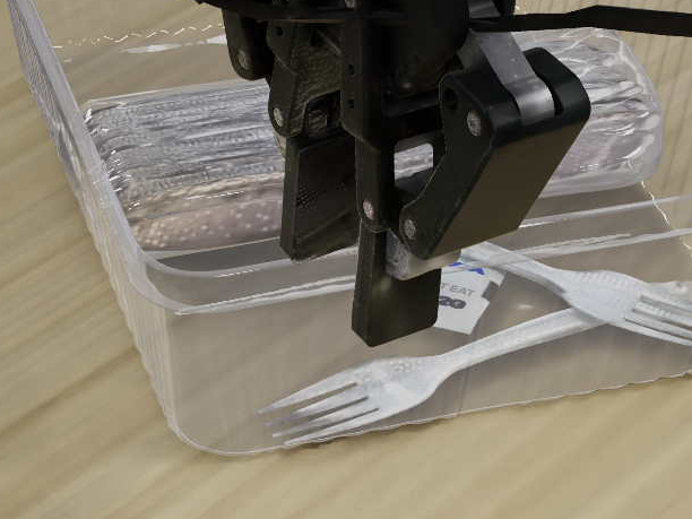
Operator: How far away from the viewer does the spot at (493, 209) sit? Give it in cm.
Robot: 62.0 cm
Operator: What is the distance between the camera and the spot at (524, 94)? Give it in cm.
Robot: 59.1 cm
Operator: Checking: how far is the spot at (71, 362) from my camera right now? Give it in cm.
Robot: 86.5 cm
